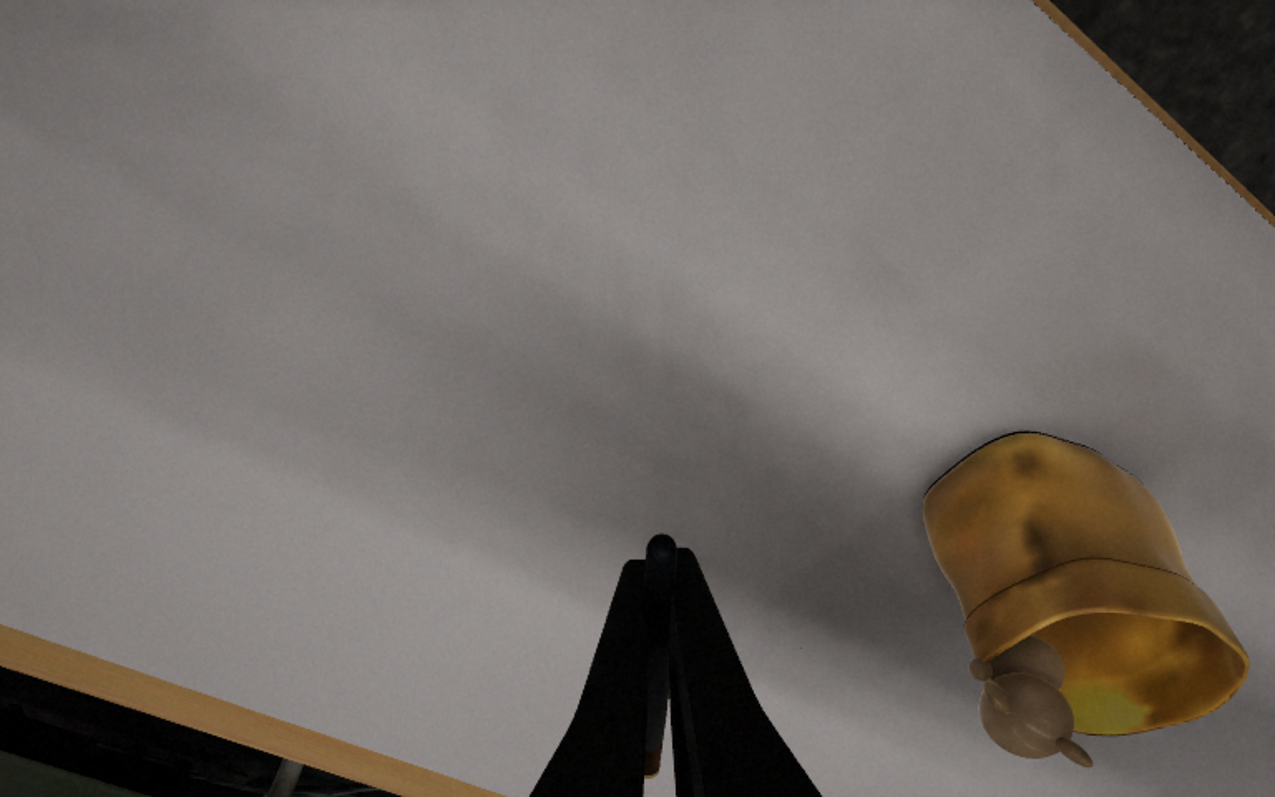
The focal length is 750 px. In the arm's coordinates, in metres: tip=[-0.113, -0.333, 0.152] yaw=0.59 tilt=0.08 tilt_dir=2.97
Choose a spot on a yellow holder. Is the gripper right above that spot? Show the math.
Yellow holder: at (1008, 523)
Spot straight below the gripper: (675, 206)
Error right in the image: about 0.116 m
Error up in the image: about -0.095 m
Image right, in the arm's axes = (cos(yaw), sin(yaw)) = (cos(0.59), sin(0.59)) = (0.831, 0.556)
Image up, in the arm's axes = (-sin(yaw), cos(yaw)) = (-0.556, 0.831)
Move = error right * image right + error up * image up = 0.116 * (0.831, 0.556) + (-0.095) * (-0.556, 0.831) = (0.149, -0.014) m
New position = tip + move = (-0.113, -0.333) + (0.149, -0.014) = (0.036, -0.347) m
Distance to move = sqrt(0.149^2 + (-0.014)^2) = 0.150 m
Lined up (within 0.02 m)? 0.150 >= 0.02, so no
